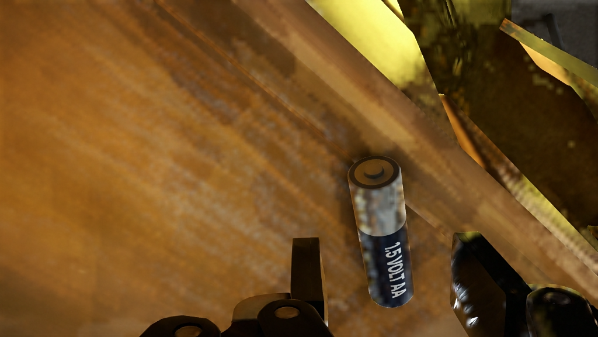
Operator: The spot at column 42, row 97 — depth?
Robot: approximately 16 cm
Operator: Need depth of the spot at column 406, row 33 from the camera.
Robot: approximately 33 cm
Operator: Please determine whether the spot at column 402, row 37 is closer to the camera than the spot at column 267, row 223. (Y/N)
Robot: N
